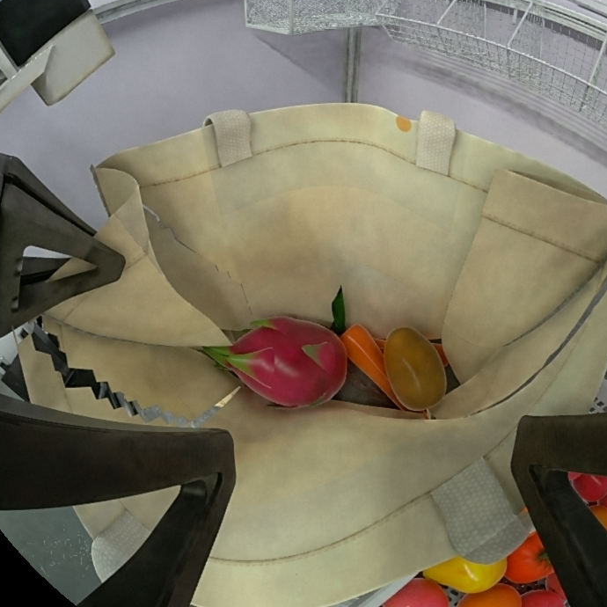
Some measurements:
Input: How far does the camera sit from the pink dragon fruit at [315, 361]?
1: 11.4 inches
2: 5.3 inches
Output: 1: 11.4 inches
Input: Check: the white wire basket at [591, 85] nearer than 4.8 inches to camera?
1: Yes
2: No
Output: 2: No
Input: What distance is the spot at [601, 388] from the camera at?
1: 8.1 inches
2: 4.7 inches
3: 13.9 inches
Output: 1: 8.1 inches
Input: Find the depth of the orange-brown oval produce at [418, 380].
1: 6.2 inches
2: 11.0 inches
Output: 2: 11.0 inches
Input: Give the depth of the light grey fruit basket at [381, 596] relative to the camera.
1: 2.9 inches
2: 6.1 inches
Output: 2: 6.1 inches
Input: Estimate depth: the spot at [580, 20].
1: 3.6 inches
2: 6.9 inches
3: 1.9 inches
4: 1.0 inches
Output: 2: 6.9 inches
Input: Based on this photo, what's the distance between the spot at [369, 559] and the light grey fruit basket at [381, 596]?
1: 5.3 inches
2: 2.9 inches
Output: 1: 5.3 inches
